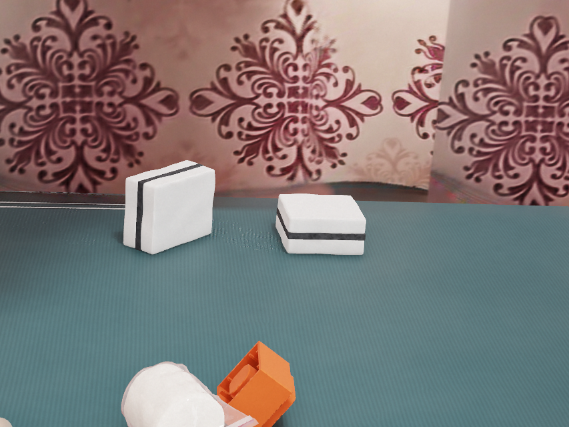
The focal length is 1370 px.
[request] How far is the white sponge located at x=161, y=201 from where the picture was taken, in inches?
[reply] Close to 33.5 in.
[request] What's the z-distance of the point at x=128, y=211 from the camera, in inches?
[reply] Approximately 33.9 in.
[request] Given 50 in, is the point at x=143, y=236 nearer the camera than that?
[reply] yes
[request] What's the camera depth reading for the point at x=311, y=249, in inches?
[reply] Estimated at 34.6 in.
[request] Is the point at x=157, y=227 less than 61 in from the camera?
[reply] yes
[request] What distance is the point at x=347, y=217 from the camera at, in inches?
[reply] Estimated at 34.6 in.
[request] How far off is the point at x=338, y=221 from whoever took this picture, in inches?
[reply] 34.5 in.
